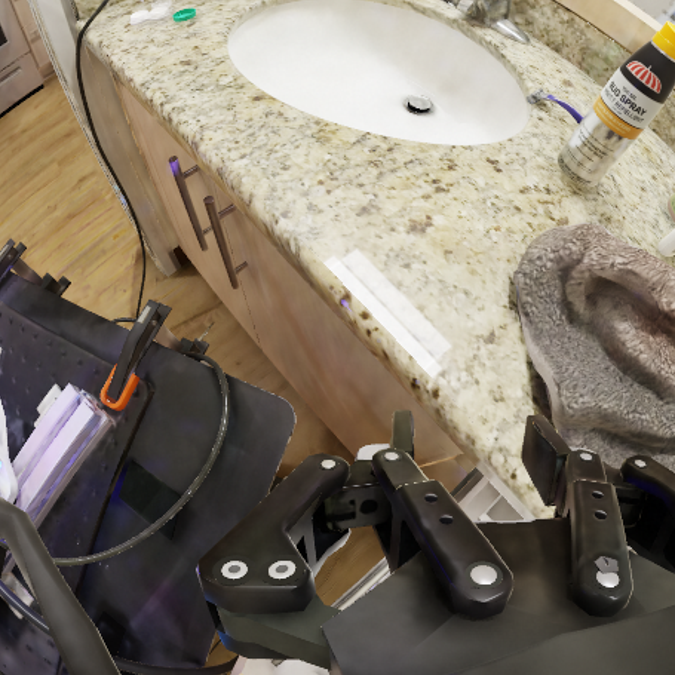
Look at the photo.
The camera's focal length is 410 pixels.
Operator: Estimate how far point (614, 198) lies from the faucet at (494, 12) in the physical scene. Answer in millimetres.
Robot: About 358 millimetres apart.
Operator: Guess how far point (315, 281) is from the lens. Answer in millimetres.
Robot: Depth: 299 millimetres.
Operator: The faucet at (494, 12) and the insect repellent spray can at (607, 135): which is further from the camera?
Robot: That's the faucet.
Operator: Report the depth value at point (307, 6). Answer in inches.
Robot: Approximately 20.3 inches.
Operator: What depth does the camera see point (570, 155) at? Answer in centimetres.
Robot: Its depth is about 33.2 centimetres.
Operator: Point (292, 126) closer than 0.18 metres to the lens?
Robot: Nope
